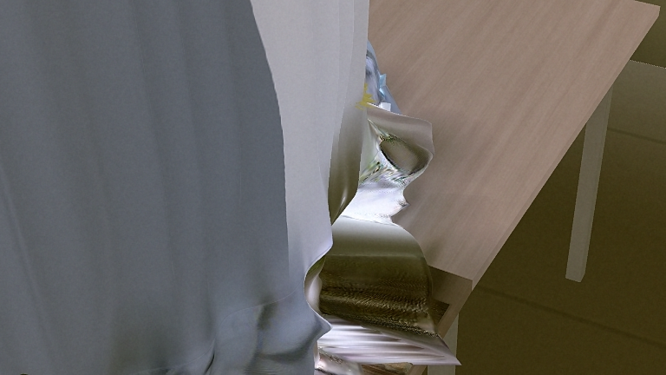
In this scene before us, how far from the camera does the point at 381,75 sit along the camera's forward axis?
2073 mm

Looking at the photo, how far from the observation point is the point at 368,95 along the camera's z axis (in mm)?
1599

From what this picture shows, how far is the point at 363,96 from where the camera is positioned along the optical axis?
159.3cm
